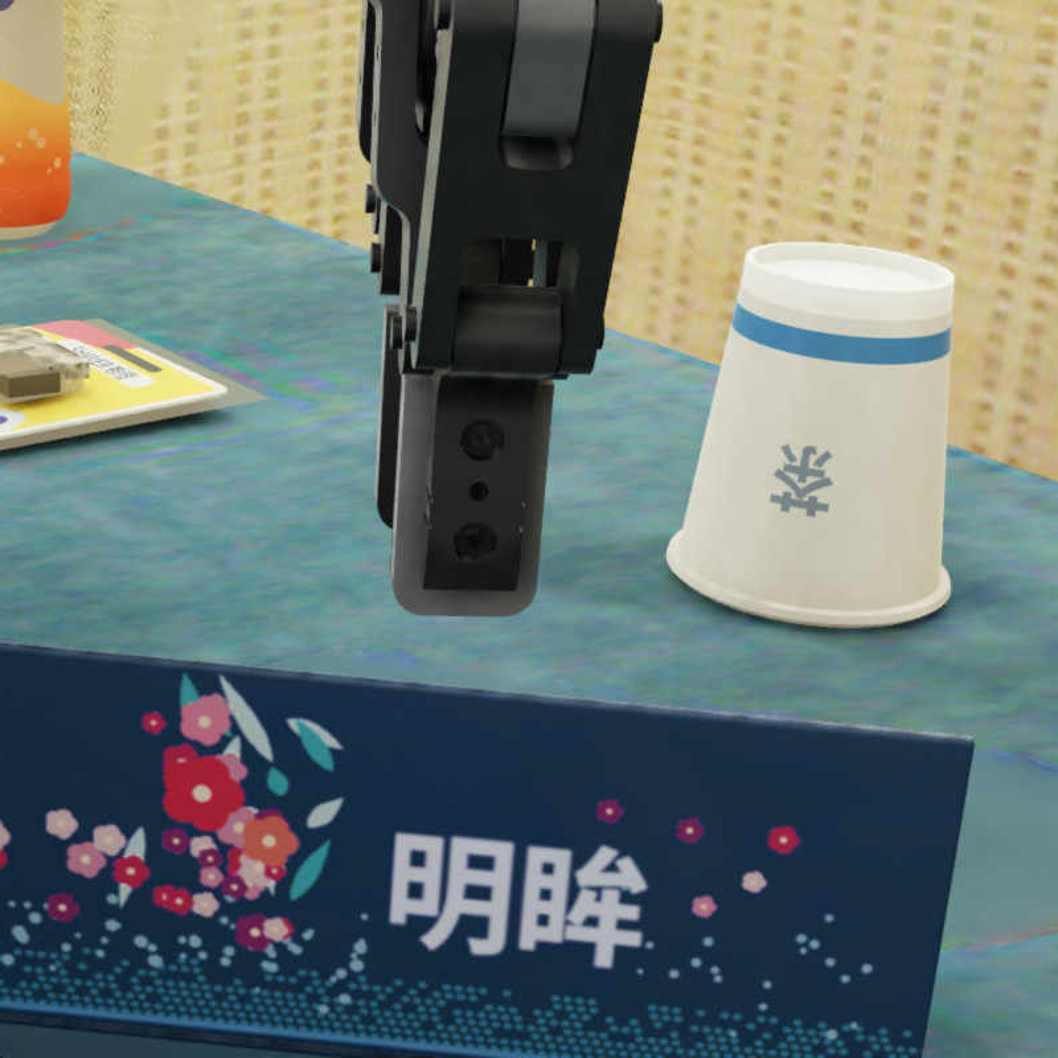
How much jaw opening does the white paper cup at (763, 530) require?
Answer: 2.3 inches
